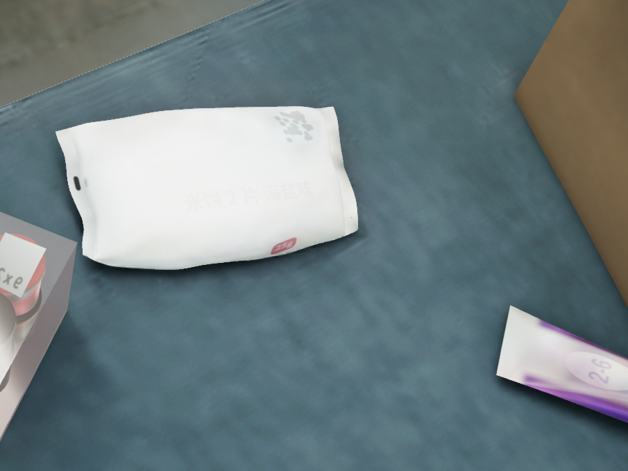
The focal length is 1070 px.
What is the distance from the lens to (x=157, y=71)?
2.296 feet

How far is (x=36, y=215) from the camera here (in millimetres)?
630

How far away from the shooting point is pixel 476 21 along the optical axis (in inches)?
30.88

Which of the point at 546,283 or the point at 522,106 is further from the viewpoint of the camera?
the point at 522,106

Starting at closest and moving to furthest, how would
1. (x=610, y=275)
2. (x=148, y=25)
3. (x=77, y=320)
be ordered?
1. (x=77, y=320)
2. (x=610, y=275)
3. (x=148, y=25)

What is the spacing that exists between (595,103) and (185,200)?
26.5 centimetres

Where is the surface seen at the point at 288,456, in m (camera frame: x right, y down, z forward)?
(-0.014, 0.123, 0.593)

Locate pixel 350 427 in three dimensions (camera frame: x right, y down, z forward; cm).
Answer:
(2.1, 11.0, 60.9)

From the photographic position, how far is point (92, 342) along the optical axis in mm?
600

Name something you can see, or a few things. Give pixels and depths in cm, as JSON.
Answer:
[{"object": "white soft package", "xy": [214, 170], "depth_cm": 62.7}]

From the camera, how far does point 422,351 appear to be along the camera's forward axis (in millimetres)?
643

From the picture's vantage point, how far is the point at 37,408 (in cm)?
57.5

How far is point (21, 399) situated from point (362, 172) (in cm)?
26.0

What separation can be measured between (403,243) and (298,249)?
0.07 m

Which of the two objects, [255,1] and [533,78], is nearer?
[533,78]

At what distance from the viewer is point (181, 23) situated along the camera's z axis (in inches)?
65.95

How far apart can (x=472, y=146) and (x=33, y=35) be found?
1050 mm

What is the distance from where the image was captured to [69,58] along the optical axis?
1.60 metres
